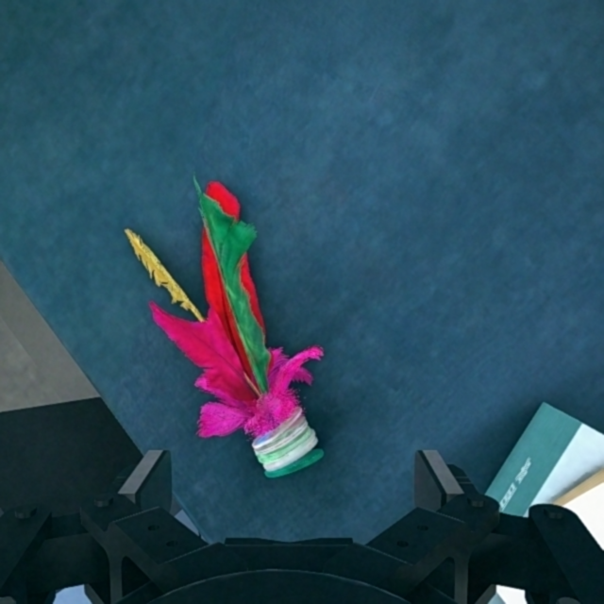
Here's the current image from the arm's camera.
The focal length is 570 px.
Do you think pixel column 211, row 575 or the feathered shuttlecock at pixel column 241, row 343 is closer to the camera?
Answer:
Pixel column 211, row 575
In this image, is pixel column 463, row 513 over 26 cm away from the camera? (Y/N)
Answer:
N
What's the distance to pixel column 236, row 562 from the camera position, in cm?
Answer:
11.1 cm
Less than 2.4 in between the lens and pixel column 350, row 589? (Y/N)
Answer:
N
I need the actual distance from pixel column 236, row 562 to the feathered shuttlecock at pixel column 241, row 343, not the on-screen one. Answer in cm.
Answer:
25.7 cm
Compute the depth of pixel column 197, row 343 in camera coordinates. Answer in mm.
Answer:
348 mm
